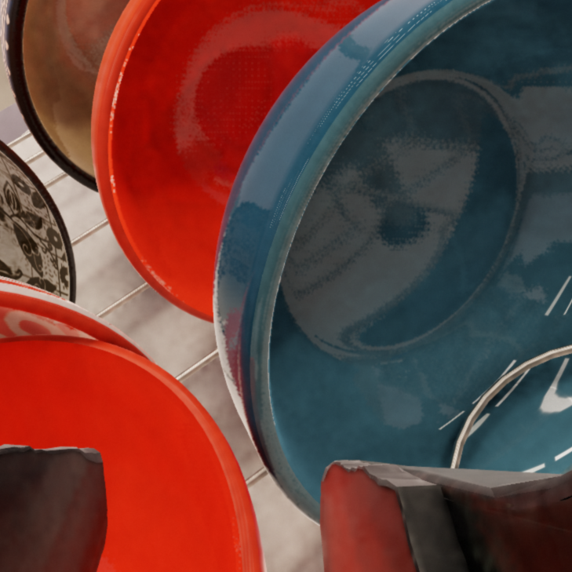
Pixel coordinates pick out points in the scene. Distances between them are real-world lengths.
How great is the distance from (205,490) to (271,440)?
1.8cm

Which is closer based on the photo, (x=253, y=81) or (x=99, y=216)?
(x=253, y=81)

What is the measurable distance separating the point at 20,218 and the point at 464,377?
0.452 feet

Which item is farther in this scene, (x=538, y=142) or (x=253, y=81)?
(x=253, y=81)

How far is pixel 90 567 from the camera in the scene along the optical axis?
0.299ft

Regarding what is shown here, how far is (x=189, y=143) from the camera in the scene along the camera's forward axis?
0.218 meters

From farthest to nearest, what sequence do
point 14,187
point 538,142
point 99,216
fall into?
point 99,216 > point 14,187 > point 538,142

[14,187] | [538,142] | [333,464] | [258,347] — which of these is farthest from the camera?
[14,187]

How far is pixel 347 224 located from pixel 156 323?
142 mm

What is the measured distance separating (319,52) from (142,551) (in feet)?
0.335

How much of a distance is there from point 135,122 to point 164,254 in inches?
1.48

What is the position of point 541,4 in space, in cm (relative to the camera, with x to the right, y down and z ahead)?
(4.8, -5.3, 13.5)

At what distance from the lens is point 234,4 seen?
0.203m

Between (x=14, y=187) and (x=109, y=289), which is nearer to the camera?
(x=14, y=187)

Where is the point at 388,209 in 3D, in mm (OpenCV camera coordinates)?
(23, -17, 160)

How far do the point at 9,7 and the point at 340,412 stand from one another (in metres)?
0.141

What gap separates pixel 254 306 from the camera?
106mm

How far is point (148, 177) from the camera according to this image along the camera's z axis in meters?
0.204

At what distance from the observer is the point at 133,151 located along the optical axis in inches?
7.76

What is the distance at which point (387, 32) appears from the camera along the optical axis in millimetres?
102

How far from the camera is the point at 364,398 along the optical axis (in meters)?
0.170

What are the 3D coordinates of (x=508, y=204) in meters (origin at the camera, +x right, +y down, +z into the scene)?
(0.055, -0.020, 0.178)

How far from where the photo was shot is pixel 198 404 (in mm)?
119
